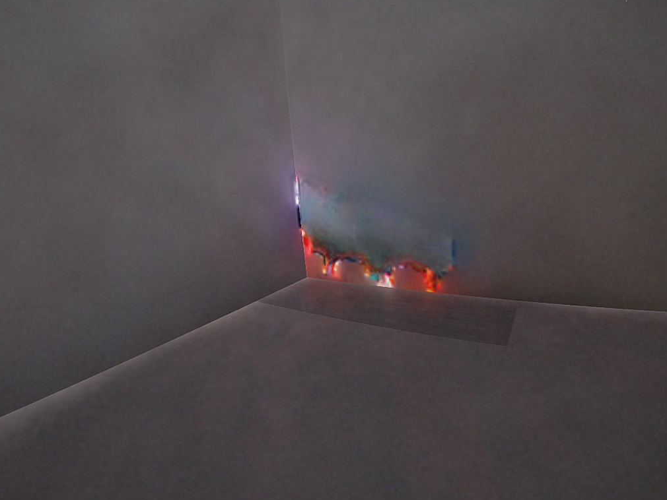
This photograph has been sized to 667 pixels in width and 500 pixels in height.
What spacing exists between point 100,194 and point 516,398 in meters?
0.637

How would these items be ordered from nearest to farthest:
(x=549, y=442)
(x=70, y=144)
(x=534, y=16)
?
1. (x=549, y=442)
2. (x=70, y=144)
3. (x=534, y=16)

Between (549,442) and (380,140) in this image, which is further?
(380,140)

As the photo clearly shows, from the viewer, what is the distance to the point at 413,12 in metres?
0.549

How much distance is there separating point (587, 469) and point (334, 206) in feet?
2.247

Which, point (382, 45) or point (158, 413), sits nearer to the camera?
point (158, 413)

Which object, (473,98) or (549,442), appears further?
(473,98)

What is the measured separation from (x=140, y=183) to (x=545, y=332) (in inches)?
27.46

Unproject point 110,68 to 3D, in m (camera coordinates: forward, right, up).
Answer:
(0.414, -0.364, 0.296)

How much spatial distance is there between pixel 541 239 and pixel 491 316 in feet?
0.554

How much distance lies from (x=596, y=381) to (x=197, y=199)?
693 mm

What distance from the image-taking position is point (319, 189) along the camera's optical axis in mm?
785

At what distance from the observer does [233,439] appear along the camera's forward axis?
31.2cm

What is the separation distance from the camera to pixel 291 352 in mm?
497

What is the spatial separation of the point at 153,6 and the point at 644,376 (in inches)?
38.01

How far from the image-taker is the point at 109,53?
1.333 ft

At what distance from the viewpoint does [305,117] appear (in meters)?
0.757

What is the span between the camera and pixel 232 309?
674 millimetres

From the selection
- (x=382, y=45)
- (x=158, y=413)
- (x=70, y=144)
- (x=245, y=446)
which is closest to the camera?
(x=245, y=446)

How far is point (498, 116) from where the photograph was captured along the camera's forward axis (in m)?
0.523

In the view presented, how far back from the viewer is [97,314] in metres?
0.438

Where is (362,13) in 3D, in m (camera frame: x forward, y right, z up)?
(0.606, 0.064, 0.511)

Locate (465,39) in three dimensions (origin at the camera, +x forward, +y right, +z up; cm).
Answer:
(51.2, 24.6, 39.2)
